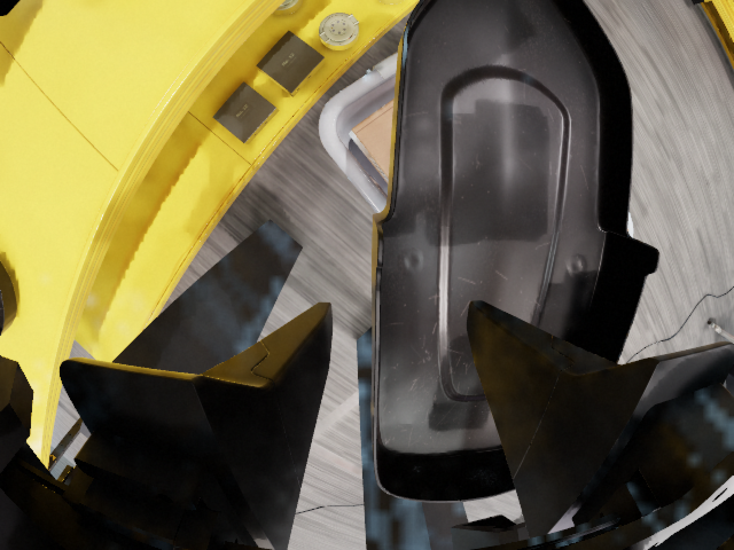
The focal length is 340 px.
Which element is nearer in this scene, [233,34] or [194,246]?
[233,34]

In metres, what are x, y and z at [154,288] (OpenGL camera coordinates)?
(-0.631, -0.039, -0.867)

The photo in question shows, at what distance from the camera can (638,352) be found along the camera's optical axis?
132.4 cm

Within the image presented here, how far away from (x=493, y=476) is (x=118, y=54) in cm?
50.6

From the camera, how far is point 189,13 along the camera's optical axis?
0.750 feet

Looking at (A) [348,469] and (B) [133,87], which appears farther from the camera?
(A) [348,469]

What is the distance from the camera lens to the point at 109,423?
0.126 ft

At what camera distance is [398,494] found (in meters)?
0.17

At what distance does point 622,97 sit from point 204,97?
87.5cm

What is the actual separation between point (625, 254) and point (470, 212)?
0.09 m

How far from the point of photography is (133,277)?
2.796ft

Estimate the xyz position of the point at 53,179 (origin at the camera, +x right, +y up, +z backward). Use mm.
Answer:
(-375, 115, -269)

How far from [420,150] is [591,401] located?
13.1 cm

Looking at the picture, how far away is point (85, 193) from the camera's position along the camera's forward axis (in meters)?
0.28

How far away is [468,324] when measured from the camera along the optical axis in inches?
4.21

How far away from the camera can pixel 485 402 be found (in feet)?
0.65

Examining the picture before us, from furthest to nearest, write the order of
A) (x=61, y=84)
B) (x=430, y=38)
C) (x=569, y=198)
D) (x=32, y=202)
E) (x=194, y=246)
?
(x=194, y=246), (x=32, y=202), (x=61, y=84), (x=569, y=198), (x=430, y=38)
